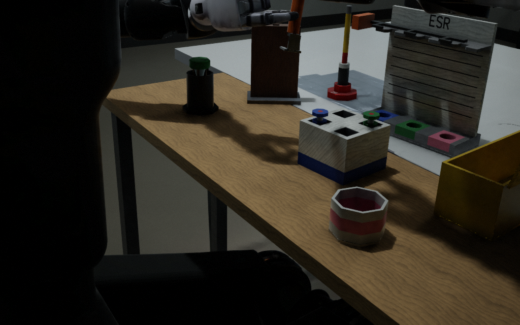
- Along the viewing direction, how far away is the rod at [342, 71]? (Unit: inches)
- ~44.2 inches.
- Is the small octagonal container at [348, 210] small enough across to fit a 5.7 inches opening?
- Yes.
- Which would the camera see as farther away: the small octagonal container at [348, 210] or the rack at [433, 103]?
- The rack.
- Which has the lower depth value, the dark cylinder at [198, 98] or the block at [339, 155]?
- The block.
- Q: distance between the small octagonal container at [348, 210] and the rod at [342, 71]? (Unit: inches)
- ~20.8 inches.
